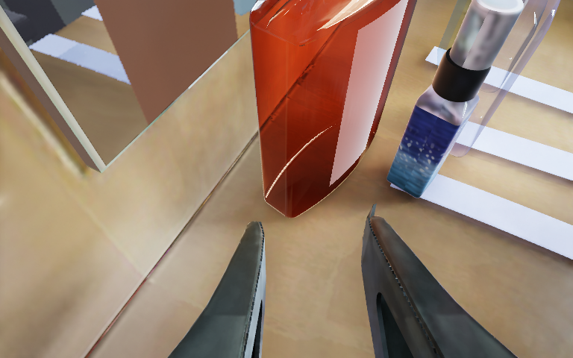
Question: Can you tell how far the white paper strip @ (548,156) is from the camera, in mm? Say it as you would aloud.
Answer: one hundred seventy-two millimetres

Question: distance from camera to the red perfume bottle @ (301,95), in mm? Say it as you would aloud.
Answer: ninety-six millimetres

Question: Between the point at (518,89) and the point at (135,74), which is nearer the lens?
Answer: the point at (135,74)

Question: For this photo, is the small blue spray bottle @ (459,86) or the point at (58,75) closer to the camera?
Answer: the point at (58,75)

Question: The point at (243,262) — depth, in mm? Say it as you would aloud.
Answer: seventy-six millimetres

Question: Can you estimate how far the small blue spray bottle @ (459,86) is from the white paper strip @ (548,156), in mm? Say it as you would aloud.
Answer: ninety-seven millimetres

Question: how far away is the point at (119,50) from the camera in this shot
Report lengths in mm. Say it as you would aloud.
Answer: seventy-nine millimetres

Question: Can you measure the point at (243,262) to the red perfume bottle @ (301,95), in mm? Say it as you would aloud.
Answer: forty-seven millimetres

